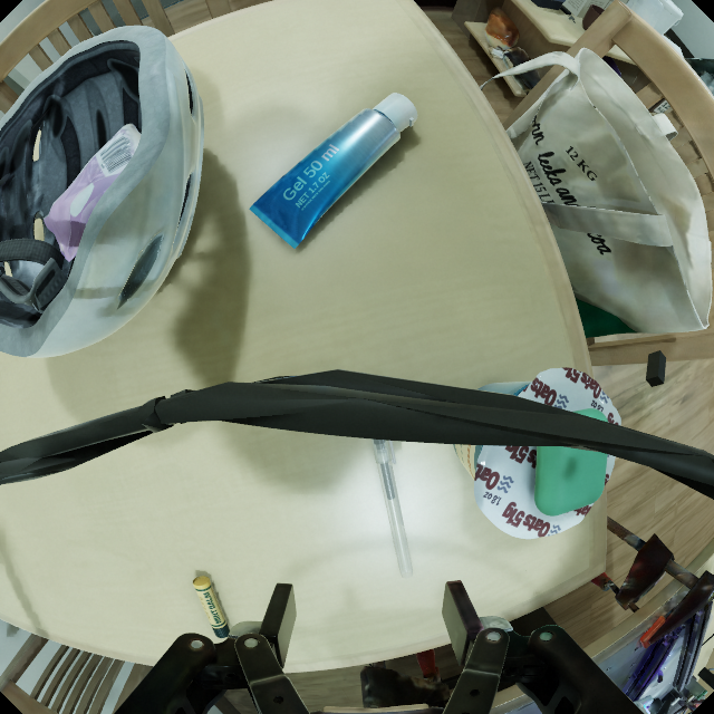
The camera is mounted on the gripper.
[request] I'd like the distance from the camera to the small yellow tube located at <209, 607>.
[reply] 217 mm
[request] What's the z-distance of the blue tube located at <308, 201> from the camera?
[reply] 223 mm
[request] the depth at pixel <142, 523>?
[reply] 233 mm
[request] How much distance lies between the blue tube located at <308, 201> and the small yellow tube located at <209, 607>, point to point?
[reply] 343 mm
